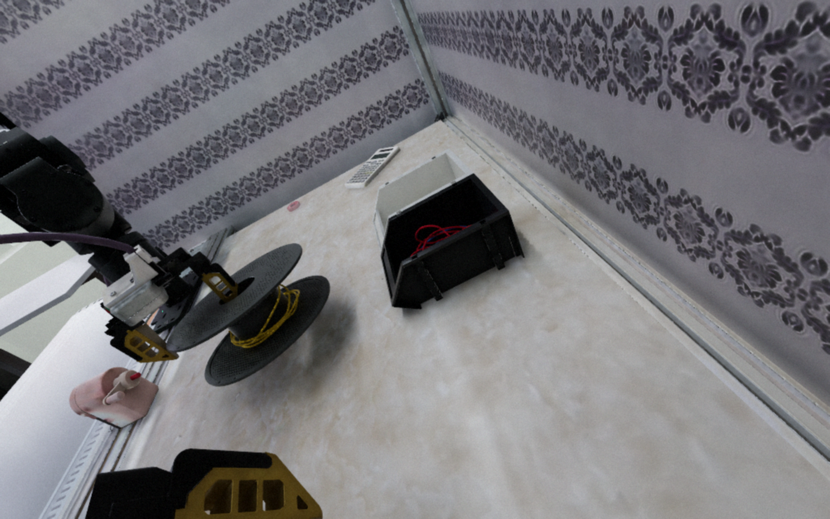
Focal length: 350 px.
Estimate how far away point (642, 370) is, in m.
0.300
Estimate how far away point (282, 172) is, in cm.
102.1
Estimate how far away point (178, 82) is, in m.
0.850
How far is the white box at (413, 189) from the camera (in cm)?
59.6
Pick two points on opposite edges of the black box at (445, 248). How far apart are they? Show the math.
Physical size ≈ 13.3 cm
Endpoints: (421, 200), (462, 282)
Apparent size = √((462 - 421)² + (282 - 200)²) = 92 px
